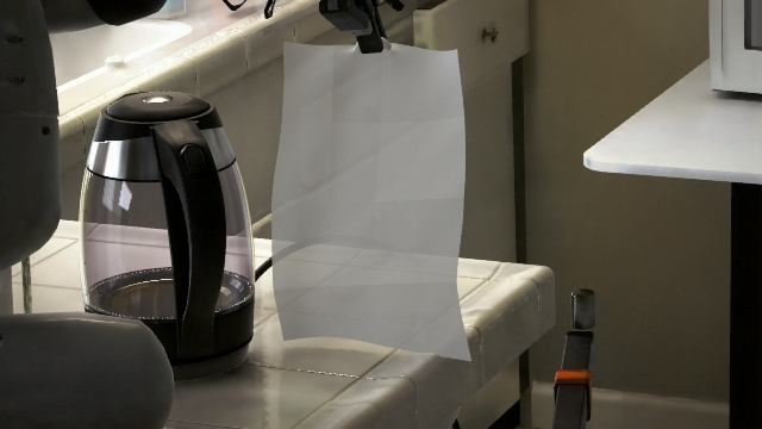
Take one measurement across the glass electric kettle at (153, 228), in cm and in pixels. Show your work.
Real span ~ 15.6 cm
Edge pixels: (78, 228), (252, 228)
Span in pixels = 252 - 78 = 174 px
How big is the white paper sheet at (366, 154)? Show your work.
Real span ~ 26.9 cm
Edge pixels: (364, 53), (372, 342)
Span in pixels = sqrt((372 - 364)**2 + (342 - 53)**2) = 289 px
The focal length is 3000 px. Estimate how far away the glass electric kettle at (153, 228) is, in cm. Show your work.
Distance from the camera = focal length * real span / span in pixels = 3000 * 15.6 / 174 = 269.0 cm
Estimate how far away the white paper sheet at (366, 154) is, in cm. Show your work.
Distance from the camera = focal length * real span / span in pixels = 3000 * 26.9 / 289 = 279.2 cm
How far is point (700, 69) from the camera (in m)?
4.642
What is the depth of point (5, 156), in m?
2.089
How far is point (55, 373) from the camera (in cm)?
208.3
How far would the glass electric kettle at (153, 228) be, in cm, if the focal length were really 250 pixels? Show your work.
Distance from the camera = focal length * real span / span in pixels = 250 * 15.6 / 174 = 22.4 cm
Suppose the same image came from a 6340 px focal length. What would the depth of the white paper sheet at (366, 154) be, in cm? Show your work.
Distance from the camera = focal length * real span / span in pixels = 6340 * 26.9 / 289 = 590.1 cm
